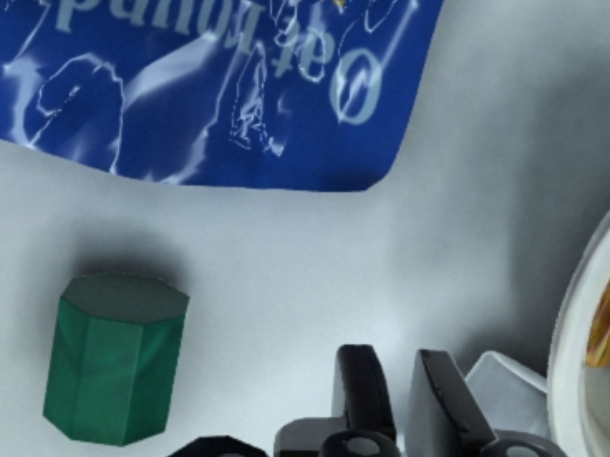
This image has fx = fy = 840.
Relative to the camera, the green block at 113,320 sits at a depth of 0.238 m.
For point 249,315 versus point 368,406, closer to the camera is point 368,406.
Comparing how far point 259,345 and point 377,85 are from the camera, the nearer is point 377,85.
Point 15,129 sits 0.218 m from the camera.
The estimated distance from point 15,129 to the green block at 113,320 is 0.059 m.
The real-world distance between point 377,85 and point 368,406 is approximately 0.123 m.
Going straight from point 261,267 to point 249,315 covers 0.017 m.
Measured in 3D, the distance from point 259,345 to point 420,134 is 0.088 m.
